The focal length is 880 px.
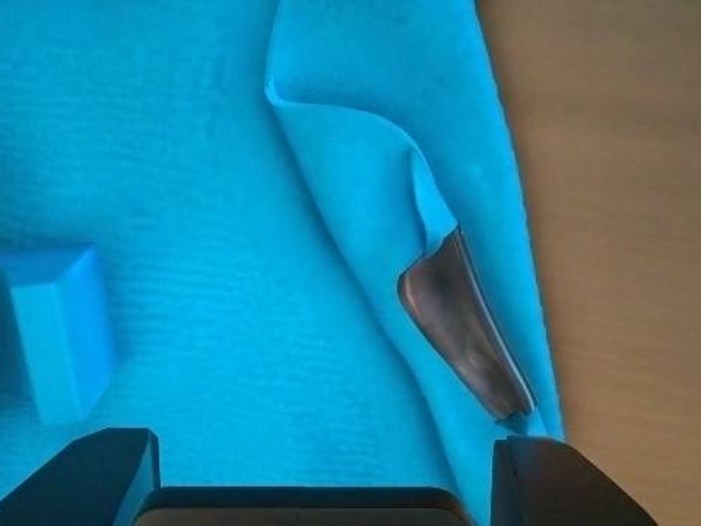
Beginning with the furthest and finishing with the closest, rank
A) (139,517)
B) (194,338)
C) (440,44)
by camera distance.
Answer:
(194,338)
(440,44)
(139,517)

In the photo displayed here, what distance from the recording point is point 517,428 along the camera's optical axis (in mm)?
193

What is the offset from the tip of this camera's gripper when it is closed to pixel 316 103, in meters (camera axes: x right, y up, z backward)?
(-0.003, 0.068, -0.040)

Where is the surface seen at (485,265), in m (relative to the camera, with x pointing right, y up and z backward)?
(0.029, 0.000, -0.191)

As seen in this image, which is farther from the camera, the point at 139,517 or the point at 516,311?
the point at 516,311

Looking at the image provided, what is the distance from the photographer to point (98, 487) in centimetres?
11.6

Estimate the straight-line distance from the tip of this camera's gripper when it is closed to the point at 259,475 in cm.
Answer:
7.4

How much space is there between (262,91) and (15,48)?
0.050 meters

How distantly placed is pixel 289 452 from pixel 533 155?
88 millimetres

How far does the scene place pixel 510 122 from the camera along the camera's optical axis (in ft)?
0.615

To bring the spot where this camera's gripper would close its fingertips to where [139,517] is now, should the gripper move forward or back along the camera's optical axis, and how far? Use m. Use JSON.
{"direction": "back", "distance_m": 0.073}

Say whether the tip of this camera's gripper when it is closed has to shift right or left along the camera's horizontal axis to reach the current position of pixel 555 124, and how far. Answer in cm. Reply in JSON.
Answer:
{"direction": "right", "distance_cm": 4.8}

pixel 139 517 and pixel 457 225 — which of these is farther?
pixel 457 225

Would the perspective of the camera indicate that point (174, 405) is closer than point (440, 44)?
No

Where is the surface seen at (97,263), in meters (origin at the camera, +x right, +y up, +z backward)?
(-0.055, 0.000, -0.191)

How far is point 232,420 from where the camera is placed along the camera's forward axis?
0.206m

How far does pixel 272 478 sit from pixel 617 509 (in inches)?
4.53

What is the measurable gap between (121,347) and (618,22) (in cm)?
12.8

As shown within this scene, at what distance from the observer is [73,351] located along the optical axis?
6.77 inches

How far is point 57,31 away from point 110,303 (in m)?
0.058

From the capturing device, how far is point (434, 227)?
179mm

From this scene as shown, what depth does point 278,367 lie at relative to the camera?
20.2 centimetres

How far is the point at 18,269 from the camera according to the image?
0.578ft

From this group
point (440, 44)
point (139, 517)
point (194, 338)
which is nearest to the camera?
point (139, 517)

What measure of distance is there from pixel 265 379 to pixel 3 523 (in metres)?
0.098

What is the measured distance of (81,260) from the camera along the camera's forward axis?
181 millimetres

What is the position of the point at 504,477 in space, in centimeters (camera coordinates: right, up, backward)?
(2.1, -3.0, -12.2)
